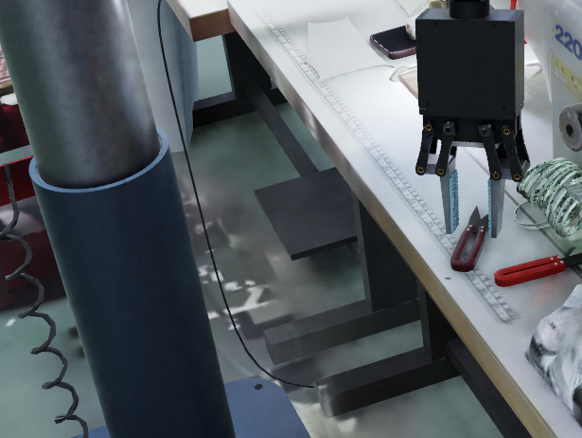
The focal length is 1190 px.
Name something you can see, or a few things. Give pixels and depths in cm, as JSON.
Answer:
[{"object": "black smartphone", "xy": [397, 44], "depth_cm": 155.9}, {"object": "white fabric panel", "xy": [352, 54], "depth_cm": 157.1}, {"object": "dark red thread snips", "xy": [467, 237], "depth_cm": 117.5}, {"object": "green white cord coil", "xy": [553, 165], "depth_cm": 112.7}]

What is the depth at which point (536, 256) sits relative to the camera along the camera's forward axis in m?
1.15

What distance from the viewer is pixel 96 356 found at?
139.3 cm

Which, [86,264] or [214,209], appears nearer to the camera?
[86,264]

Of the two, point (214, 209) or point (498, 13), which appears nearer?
point (498, 13)

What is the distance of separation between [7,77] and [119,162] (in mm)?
1235

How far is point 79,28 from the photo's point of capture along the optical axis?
116.4 cm

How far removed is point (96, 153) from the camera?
4.051ft

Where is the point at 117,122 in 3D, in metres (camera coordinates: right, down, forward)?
(-0.180, -0.100, 1.230)

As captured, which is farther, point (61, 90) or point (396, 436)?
point (396, 436)

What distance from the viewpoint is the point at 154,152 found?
1290mm

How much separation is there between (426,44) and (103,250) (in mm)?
428

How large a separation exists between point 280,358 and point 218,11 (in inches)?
29.41

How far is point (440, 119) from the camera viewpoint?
44.50 inches

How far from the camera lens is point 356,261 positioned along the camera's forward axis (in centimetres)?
252.3

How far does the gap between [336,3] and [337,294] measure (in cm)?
84.9

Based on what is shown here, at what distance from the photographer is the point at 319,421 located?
83.78 inches

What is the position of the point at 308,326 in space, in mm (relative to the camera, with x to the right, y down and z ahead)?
(35, 206, 2279)
